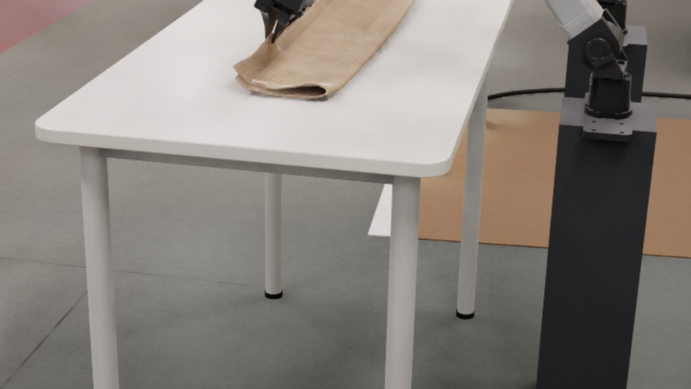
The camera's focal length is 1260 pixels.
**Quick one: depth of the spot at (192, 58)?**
7.0 ft

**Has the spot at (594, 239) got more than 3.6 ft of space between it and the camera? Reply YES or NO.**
YES

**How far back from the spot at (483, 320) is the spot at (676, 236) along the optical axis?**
1.5 ft

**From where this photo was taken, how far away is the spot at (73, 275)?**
10.4 ft

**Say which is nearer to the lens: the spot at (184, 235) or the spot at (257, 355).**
The spot at (257, 355)

